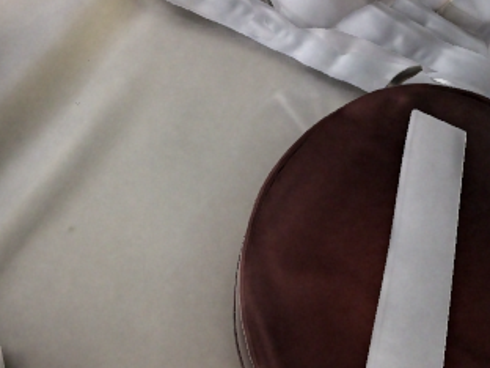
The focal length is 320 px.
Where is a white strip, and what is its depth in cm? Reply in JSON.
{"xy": [415, 294], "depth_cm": 14.5}
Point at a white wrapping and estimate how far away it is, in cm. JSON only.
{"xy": [459, 10], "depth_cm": 31.7}
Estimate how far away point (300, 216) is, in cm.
16.7
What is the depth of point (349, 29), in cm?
31.1
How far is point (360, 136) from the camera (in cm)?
18.7
